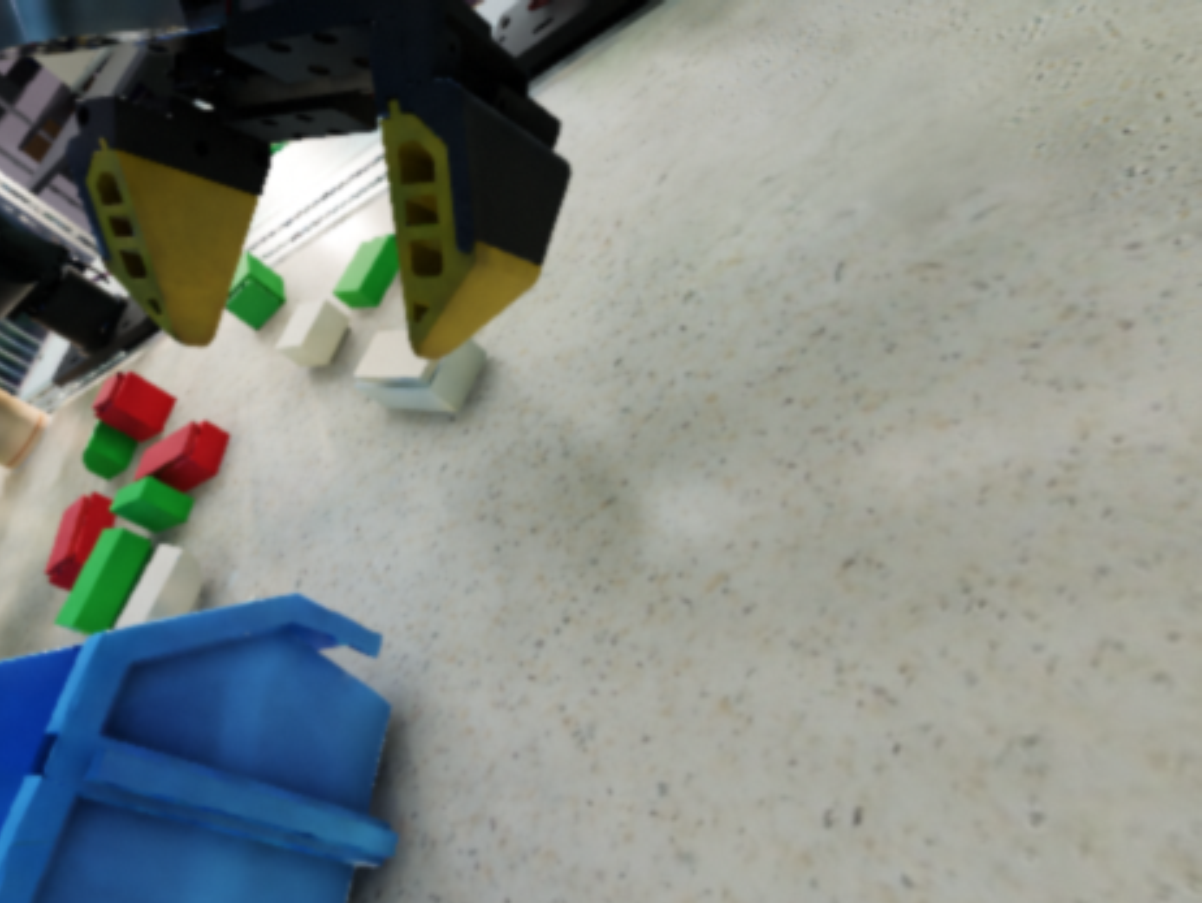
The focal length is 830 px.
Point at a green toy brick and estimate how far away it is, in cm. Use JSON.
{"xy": [368, 274], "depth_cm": 47.3}
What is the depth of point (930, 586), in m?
0.202
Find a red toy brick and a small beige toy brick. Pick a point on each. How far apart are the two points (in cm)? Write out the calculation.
Red toy brick: at (204, 443), depth ~ 51.1 cm
Small beige toy brick: at (323, 334), depth ~ 47.2 cm
Gap in the image plane ~ 10.3 cm
Depth gap = 51.1 - 47.2 = 3.9 cm
Total distance = sqrt(gap in the image plane**2 + depth gap**2) = sqrt(10.3**2 + 3.9**2) = 11.0 cm
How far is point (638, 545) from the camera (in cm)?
26.8
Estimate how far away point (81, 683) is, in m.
0.211
